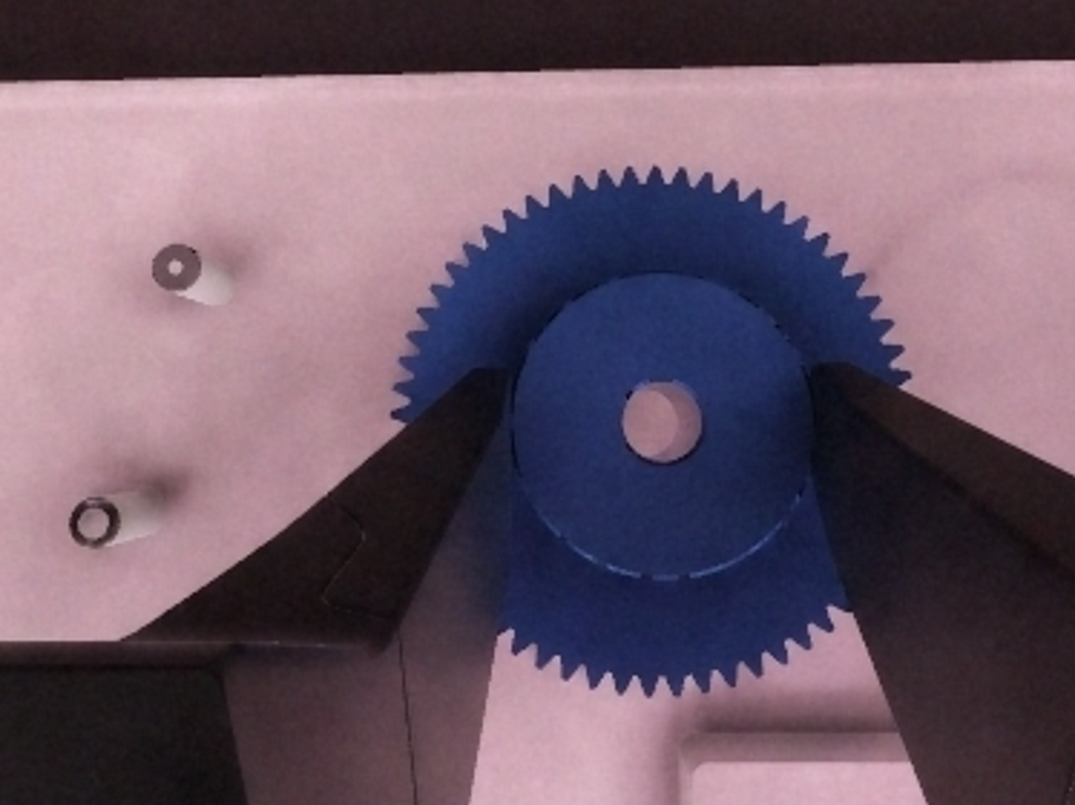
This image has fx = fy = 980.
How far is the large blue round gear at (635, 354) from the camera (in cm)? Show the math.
Physical span ≈ 6.2 cm
Endpoints: (551, 184), (787, 663)
Apparent span = √((787 - 551)² + (663 - 184)²) = 534 px
Distance = focal length · physical span / apparent span = 980 · 6.2 / 534 = 11.4 cm
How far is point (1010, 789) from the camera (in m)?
0.070
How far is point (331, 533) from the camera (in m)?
0.070
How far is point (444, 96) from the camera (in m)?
0.174
